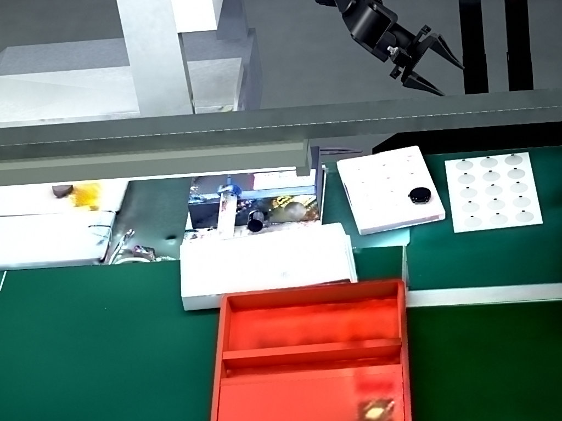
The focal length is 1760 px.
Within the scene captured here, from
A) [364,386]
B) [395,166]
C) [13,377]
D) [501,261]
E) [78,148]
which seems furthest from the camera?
[395,166]

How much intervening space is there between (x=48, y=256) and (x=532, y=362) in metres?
0.93

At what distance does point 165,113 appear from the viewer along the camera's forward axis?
11.132 feet

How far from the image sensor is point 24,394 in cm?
279.6

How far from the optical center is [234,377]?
2.75m

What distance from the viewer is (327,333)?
2.81m

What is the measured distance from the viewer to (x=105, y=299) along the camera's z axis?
2972 mm

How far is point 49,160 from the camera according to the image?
2024 mm

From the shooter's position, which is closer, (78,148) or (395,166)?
(78,148)

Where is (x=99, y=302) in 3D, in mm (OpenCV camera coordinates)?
(-305, 155, 2968)

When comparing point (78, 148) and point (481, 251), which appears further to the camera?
point (481, 251)

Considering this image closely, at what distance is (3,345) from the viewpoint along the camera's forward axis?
9.535 ft

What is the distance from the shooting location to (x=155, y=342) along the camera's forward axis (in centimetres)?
286.1

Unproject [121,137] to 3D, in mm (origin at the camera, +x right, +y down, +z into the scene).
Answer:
(-182, -83, 2007)

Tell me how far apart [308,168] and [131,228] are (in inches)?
51.46

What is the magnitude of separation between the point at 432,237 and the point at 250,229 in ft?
1.07

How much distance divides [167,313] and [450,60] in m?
0.68
